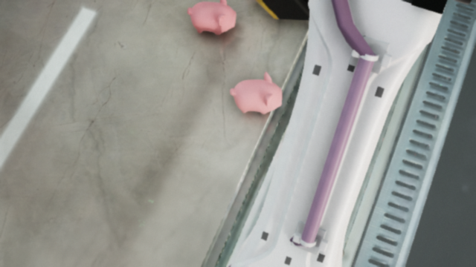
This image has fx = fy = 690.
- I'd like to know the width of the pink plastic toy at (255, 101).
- 4.2 cm.
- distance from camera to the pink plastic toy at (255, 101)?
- 63.2 cm.
